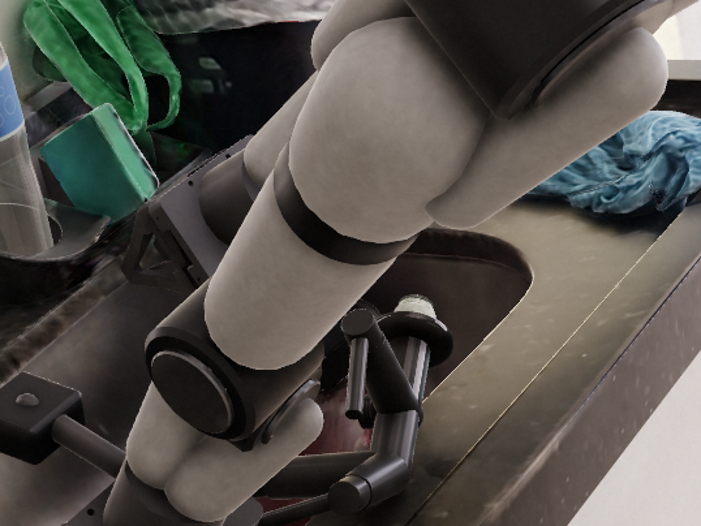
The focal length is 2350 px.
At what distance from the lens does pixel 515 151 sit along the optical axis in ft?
2.79

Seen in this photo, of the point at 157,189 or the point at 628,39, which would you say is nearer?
the point at 628,39

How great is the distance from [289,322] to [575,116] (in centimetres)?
19.0

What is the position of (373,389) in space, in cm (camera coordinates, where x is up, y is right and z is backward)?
(-7.0, 1.2, -128.9)

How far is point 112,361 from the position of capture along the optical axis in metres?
1.66

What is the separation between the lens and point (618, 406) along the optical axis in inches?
53.23

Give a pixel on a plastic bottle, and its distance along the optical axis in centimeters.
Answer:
(17, 212), 159.6 centimeters

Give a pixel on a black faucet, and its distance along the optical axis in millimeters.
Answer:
(400,361), 1323 millimeters

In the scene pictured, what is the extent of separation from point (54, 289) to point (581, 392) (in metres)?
0.45

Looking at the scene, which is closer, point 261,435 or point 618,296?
point 261,435

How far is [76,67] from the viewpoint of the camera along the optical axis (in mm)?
1708

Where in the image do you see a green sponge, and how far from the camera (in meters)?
[94,160], 1.625 meters

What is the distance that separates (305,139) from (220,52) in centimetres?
83.8

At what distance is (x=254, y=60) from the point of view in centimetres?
170.4

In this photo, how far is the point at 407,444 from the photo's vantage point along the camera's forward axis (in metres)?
1.29

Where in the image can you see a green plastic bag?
(86, 46)

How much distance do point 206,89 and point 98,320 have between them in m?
0.20

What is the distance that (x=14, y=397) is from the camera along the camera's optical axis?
1184 mm

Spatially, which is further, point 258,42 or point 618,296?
point 258,42

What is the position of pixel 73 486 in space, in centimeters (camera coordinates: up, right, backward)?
(-15.4, -19.1, -162.4)

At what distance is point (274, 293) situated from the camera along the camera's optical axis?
0.96 meters
